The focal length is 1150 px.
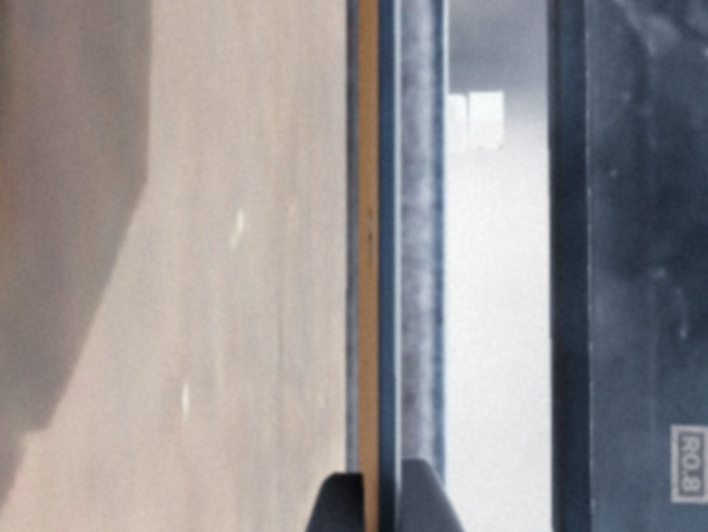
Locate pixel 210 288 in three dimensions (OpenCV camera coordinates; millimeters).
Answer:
(-35, 5, 278)

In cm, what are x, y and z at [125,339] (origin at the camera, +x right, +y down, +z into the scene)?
(-4.2, 1.4, 21.4)

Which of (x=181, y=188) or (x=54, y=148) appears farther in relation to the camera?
(x=181, y=188)

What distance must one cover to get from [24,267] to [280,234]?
20.5cm

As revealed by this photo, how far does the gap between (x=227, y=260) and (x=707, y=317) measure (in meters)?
0.32

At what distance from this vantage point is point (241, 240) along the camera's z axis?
12.31 inches

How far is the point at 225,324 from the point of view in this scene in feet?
0.96

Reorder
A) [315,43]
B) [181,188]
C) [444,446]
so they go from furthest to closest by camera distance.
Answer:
[444,446]
[315,43]
[181,188]

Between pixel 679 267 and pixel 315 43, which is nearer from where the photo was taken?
pixel 315 43

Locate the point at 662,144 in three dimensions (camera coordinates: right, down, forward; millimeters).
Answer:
(147, -58, 549)

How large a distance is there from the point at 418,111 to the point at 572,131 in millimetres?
78

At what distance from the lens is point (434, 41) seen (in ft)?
1.79

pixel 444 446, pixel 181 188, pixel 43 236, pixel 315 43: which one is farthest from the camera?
pixel 444 446

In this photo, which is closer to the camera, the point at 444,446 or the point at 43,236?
the point at 43,236

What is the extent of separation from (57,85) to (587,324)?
0.41m

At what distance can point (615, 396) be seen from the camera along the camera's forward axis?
0.55 m

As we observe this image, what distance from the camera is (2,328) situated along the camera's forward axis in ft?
0.52

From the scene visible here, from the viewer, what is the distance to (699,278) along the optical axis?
0.55 meters

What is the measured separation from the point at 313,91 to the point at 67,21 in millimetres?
260

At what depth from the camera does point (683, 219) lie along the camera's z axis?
0.55 metres

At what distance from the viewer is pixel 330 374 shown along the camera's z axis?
1.588ft

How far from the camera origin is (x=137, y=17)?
0.22 meters

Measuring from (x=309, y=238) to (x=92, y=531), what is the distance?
0.24 metres
